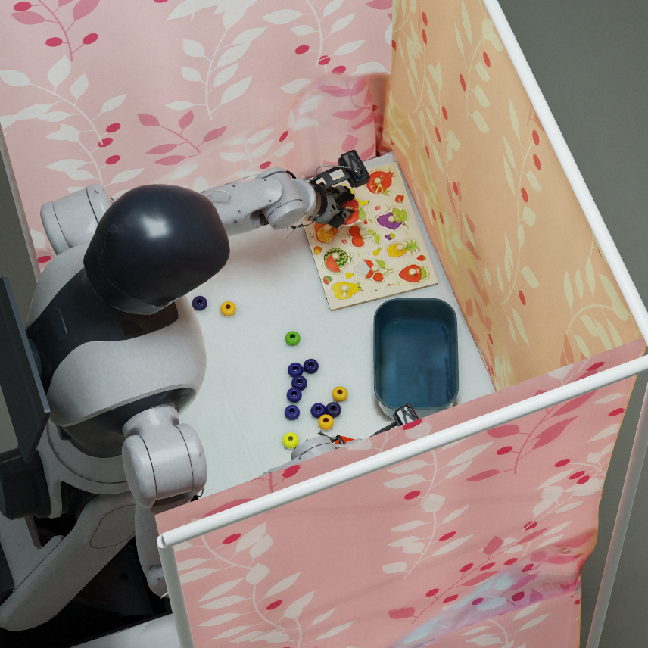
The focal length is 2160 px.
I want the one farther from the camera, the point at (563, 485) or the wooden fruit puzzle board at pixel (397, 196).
the wooden fruit puzzle board at pixel (397, 196)
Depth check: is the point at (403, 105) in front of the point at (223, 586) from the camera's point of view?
no
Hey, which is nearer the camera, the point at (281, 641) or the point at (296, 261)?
the point at (281, 641)
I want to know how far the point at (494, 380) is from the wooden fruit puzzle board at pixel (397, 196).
0.49 metres
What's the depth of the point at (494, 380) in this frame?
4.14 metres
